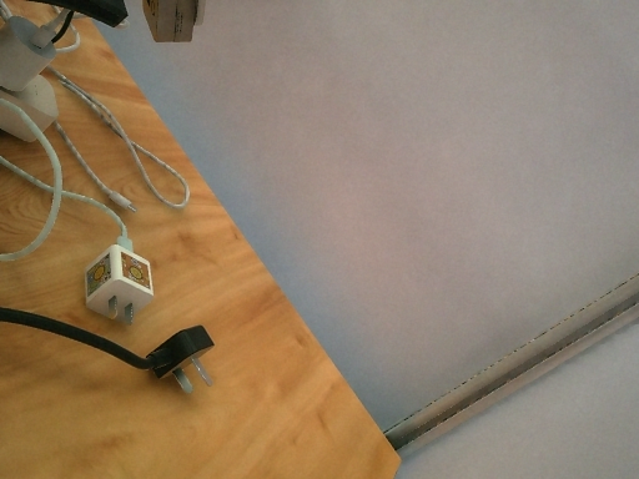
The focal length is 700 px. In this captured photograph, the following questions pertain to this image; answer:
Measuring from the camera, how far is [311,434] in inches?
22.39

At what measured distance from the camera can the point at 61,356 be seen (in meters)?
0.396

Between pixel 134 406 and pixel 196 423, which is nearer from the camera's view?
pixel 134 406

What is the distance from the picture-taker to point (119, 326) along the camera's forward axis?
0.455 m

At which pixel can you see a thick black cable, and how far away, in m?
(109, 348), 0.386 m

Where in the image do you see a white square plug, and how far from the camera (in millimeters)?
(127,281), 434 millimeters

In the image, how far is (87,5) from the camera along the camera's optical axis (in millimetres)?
397

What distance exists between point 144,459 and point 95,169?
0.818 ft

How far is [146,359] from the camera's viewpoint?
41.7cm

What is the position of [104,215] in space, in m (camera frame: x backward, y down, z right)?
(-0.521, -0.018, -0.161)

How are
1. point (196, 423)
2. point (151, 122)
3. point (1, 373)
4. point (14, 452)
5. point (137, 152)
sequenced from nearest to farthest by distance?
point (14, 452) < point (1, 373) < point (196, 423) < point (137, 152) < point (151, 122)

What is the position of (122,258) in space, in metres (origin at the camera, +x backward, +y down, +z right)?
(-0.444, 0.012, -0.125)

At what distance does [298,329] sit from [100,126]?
26.0 centimetres

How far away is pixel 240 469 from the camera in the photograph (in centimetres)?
46.5

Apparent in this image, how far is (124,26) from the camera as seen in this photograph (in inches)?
18.94

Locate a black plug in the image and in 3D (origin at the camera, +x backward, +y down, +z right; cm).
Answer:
(181, 348), at (-43.8, 6.9, -8.7)

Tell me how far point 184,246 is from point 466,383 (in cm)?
30.6

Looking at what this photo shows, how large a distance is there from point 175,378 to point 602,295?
40.6 centimetres

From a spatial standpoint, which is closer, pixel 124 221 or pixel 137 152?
pixel 124 221

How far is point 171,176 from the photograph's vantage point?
0.653 meters
